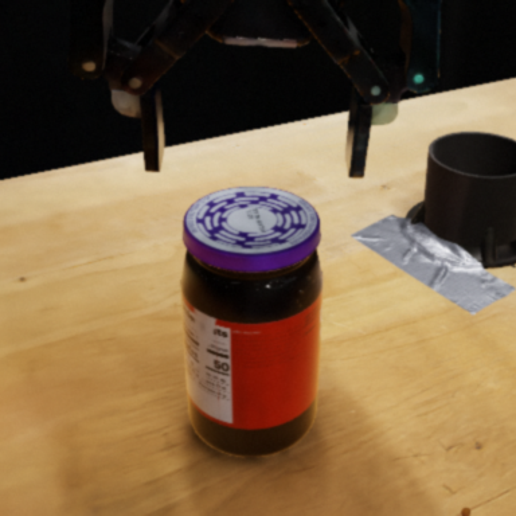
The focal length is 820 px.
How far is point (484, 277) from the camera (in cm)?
59.6
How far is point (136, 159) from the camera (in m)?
0.719
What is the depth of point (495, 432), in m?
0.468
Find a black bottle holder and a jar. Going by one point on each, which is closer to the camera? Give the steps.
Black bottle holder: at (464, 221), depth ≈ 60.1 cm
Jar: at (262, 406), depth ≈ 41.6 cm
Comparison: 41.6 < 60.1
Answer: jar
